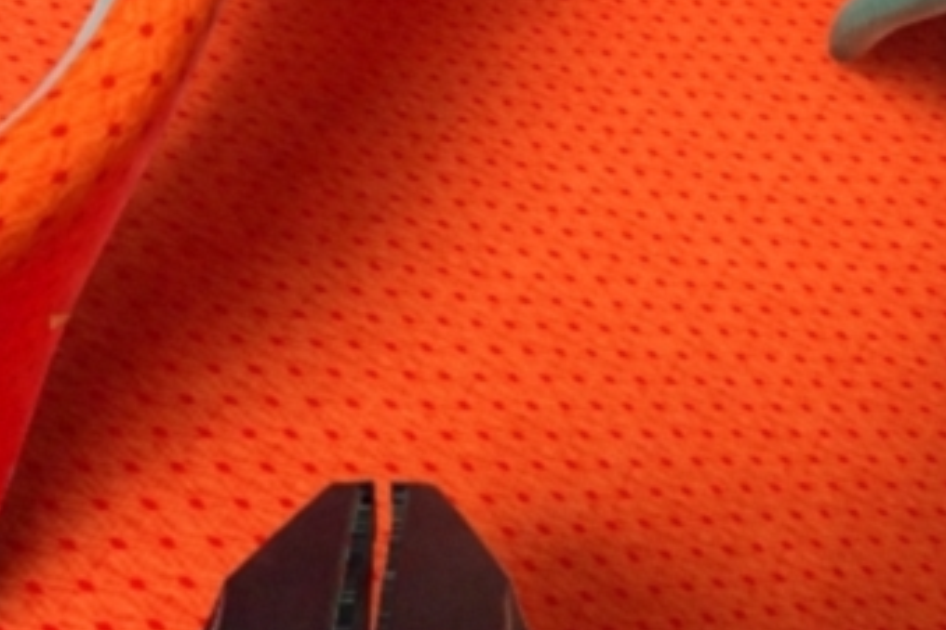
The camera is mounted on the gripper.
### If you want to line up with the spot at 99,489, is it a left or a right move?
left

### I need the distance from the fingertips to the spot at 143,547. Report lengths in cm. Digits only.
4.1

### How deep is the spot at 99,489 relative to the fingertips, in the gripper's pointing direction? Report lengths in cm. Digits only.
2.6

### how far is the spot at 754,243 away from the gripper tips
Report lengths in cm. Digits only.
9.0

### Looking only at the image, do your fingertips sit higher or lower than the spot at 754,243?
lower

